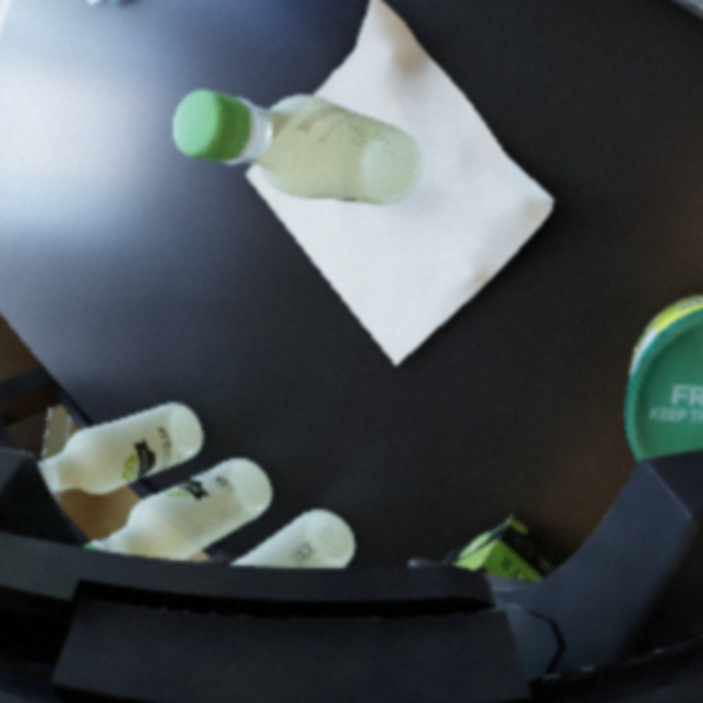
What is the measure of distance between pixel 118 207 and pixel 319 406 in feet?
0.818

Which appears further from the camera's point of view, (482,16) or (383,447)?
(383,447)

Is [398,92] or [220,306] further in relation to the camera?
[220,306]

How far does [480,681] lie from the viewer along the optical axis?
0.101 ft

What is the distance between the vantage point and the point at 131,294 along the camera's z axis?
1.499ft

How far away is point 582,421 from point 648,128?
0.162 metres

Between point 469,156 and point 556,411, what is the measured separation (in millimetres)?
150

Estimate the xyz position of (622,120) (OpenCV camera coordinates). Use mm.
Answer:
(145, -116, 256)

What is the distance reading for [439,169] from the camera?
12.03 inches

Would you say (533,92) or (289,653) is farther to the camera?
(533,92)

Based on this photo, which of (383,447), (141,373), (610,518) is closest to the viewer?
(610,518)

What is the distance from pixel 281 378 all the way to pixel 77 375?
0.256m

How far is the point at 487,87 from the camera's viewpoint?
0.287 meters

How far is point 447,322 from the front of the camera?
0.327 m

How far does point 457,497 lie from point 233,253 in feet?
0.744

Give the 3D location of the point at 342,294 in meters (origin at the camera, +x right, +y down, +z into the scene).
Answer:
(-0.006, -0.036, 0.355)

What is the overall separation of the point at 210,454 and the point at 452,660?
1.415 ft

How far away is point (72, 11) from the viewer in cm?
45.0

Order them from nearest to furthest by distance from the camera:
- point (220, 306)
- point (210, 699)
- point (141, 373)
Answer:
point (210, 699), point (220, 306), point (141, 373)

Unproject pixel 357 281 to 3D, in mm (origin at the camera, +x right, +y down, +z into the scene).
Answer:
(4, -43, 348)

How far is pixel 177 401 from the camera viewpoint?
450 mm

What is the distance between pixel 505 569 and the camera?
276 mm

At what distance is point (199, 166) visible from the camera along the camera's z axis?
0.396m
